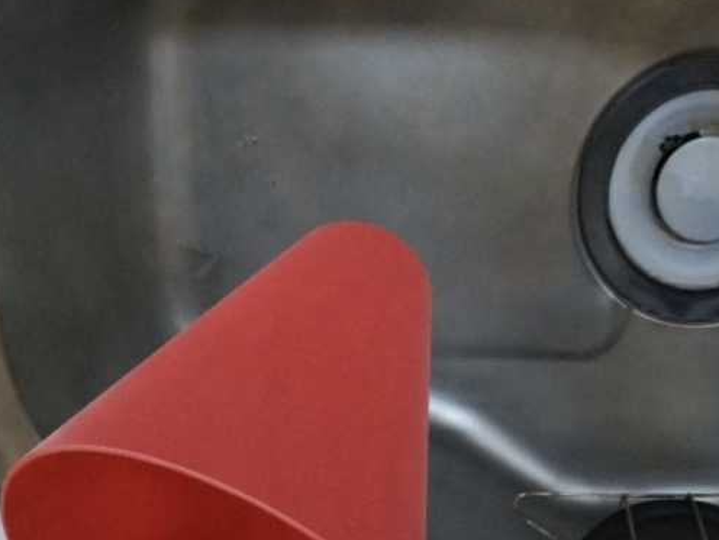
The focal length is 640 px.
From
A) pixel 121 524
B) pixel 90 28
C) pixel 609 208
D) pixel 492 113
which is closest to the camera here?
pixel 121 524

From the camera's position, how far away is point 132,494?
0.520 feet

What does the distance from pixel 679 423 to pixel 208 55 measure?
423mm

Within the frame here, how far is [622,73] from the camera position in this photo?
0.35 metres

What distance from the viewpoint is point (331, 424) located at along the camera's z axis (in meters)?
0.12

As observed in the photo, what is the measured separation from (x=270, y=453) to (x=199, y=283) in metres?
0.37

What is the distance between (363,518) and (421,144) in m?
0.31

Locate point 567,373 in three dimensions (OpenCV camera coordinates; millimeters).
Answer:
(145, 75, 429)

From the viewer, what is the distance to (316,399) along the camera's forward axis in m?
0.12

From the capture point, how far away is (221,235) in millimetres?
439

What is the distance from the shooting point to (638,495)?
37.9cm

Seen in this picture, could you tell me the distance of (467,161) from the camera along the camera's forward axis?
387 millimetres

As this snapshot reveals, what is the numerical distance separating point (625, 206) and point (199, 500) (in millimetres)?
331

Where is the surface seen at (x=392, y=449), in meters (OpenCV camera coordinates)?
(0.006, 0.036, 0.126)

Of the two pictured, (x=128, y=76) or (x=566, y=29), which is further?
(x=128, y=76)

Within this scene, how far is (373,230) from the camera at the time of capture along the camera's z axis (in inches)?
8.89

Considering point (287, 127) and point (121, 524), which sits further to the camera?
point (287, 127)
